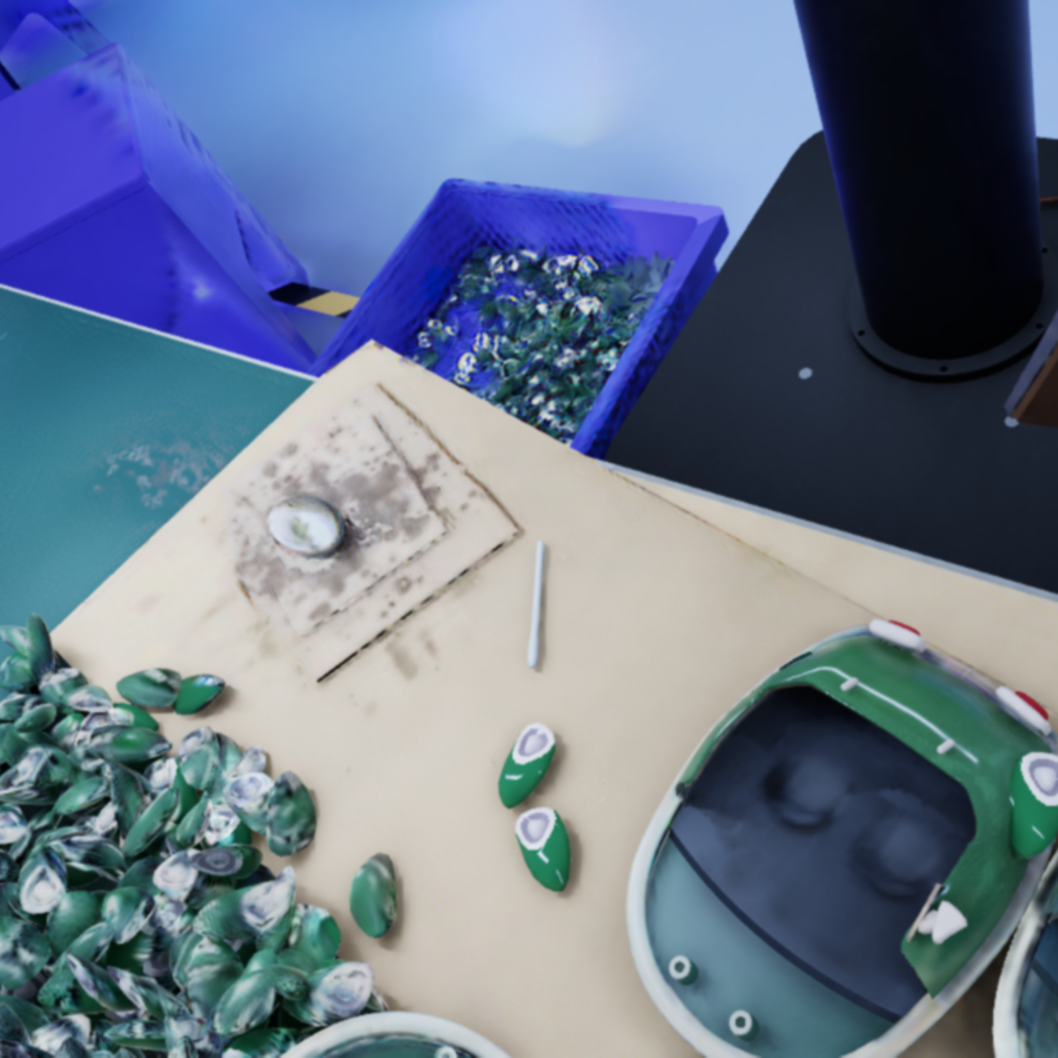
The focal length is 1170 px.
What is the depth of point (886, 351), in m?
1.045
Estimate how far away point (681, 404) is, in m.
1.096
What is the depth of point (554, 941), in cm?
49.7
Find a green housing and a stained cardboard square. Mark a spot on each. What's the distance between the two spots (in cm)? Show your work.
Green housing: at (897, 847), depth ≈ 45.0 cm
Stained cardboard square: at (444, 482), depth ≈ 65.4 cm
Difference across the image ≈ 26.3 cm
Depth difference = 65.4 - 45.0 = 20.4 cm
Distance = √(difference across the image² + depth difference²) = √(26.3² + 20.4²) = 33.3 cm
